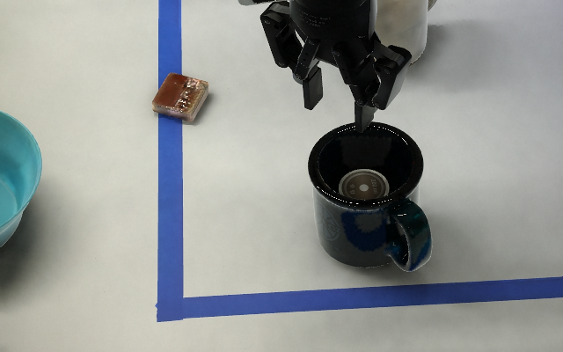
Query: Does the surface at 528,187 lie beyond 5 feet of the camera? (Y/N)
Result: Y
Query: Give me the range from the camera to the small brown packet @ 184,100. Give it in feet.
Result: It's 6.8 feet away.
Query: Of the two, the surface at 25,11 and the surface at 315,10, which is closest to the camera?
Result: That would be the surface at 315,10.
